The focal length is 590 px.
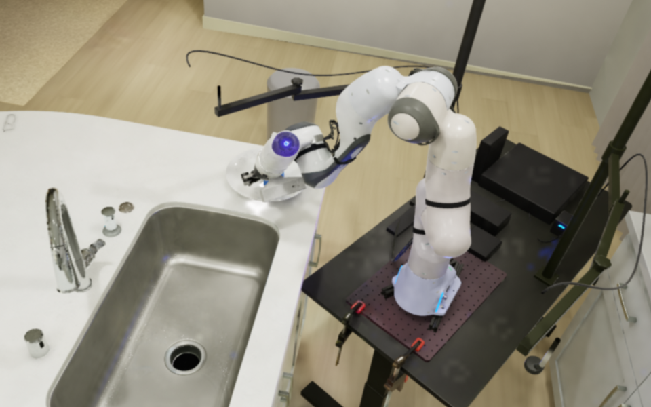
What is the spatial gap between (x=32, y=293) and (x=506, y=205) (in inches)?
62.21

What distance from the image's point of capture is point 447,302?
5.724 ft

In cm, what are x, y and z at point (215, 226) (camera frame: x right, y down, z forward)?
(-34.8, 7.2, 188.3)

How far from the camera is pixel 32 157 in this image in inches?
75.54

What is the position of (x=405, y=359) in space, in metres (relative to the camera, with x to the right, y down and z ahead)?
(0.216, 0.424, 1.612)

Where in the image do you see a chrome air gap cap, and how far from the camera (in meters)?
(33,338), 1.364 meters

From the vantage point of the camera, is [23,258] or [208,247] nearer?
[23,258]

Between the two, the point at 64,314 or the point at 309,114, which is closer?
the point at 64,314

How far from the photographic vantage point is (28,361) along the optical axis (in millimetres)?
1391

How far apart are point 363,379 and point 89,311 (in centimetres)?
133.0

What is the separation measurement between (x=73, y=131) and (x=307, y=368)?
4.331ft

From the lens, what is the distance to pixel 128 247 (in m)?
1.680

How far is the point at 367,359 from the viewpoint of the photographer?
257.3cm

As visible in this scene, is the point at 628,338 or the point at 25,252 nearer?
the point at 25,252

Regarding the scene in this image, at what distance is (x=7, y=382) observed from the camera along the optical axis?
1347 mm

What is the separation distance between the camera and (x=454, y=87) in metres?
1.366

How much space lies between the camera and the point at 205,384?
1659mm

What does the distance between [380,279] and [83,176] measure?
3.257 ft
